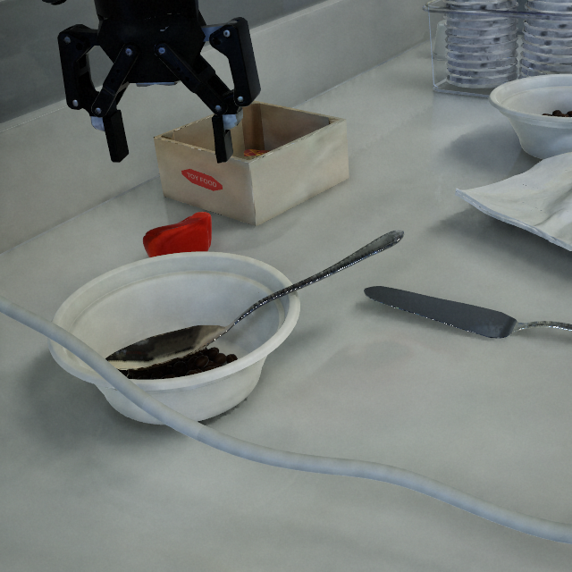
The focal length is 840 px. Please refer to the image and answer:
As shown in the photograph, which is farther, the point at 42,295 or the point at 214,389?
the point at 42,295

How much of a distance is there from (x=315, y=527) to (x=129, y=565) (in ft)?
0.315

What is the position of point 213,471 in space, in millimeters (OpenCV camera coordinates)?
(-42, 106, 481)

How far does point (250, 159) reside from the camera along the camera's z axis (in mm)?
739

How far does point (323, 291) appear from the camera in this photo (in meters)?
0.650

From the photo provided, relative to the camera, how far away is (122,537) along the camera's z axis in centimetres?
44.3

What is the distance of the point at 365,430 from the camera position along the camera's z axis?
0.501 m

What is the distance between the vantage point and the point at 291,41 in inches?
40.49

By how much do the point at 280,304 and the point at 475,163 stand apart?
383mm

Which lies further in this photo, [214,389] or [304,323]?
[304,323]

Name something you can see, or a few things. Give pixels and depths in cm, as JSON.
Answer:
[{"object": "white cable", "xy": [187, 427], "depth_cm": 42.1}, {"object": "spoon", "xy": [131, 360], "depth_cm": 54.9}]

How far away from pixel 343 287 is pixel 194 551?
276mm

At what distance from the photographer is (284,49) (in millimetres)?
1021

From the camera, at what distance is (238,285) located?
1.915 feet

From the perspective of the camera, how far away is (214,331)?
550 millimetres

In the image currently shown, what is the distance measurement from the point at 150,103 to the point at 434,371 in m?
0.463

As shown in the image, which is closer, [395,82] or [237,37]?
[237,37]

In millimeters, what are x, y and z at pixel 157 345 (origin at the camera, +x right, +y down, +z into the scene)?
(-85, 39, 560)
